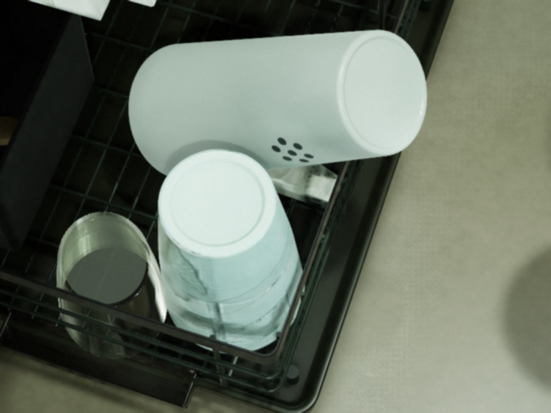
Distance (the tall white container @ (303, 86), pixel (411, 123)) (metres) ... 0.066
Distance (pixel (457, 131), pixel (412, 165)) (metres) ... 0.041
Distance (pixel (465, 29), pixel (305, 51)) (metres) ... 0.254
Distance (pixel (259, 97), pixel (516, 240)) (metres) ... 0.234
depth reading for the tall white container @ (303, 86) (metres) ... 0.771
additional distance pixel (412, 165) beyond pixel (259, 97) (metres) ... 0.164
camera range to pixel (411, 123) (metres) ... 0.788
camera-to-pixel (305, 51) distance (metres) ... 0.782
